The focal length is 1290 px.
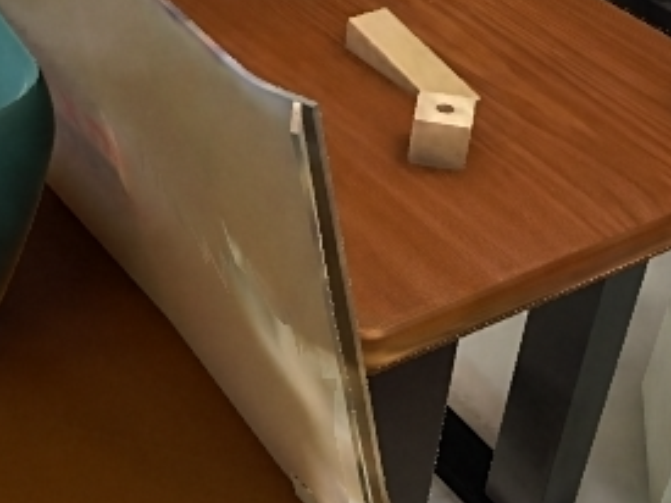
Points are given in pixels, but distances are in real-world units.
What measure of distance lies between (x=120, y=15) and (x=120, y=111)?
0.297ft

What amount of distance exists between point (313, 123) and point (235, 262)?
14.9cm

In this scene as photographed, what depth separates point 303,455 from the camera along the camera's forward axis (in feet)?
2.10

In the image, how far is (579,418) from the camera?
52.28 inches

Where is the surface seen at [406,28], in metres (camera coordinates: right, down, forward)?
(0.041, -0.133, 0.777)

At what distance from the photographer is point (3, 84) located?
72.1cm

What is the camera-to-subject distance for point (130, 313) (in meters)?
0.79

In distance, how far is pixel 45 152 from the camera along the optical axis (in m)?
0.67

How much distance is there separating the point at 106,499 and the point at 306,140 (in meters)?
0.30

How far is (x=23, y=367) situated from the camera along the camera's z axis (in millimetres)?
741

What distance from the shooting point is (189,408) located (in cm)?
72.8

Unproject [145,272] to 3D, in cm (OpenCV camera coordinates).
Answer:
(-11.4, 1.2, 76.6)

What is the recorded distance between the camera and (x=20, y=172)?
2.143ft

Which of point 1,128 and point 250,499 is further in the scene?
point 250,499

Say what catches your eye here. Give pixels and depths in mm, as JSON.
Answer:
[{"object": "wooden cube", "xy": [450, 142], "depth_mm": 680}, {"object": "upright flat panel", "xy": [201, 135], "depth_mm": 521}]

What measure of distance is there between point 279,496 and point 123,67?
246 millimetres
